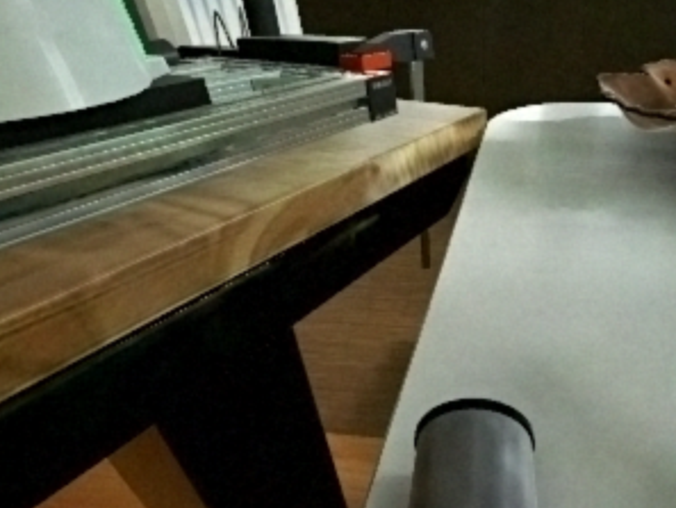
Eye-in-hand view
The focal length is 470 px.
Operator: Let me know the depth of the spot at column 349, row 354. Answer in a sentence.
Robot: From where the picture was taken, the spot at column 349, row 354 is about 131.2 cm away.
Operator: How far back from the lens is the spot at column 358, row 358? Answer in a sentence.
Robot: The camera sees the spot at column 358, row 358 at a depth of 128.7 cm.
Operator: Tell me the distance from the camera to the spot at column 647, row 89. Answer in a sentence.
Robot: The camera is separated from the spot at column 647, row 89 by 34.0 cm.
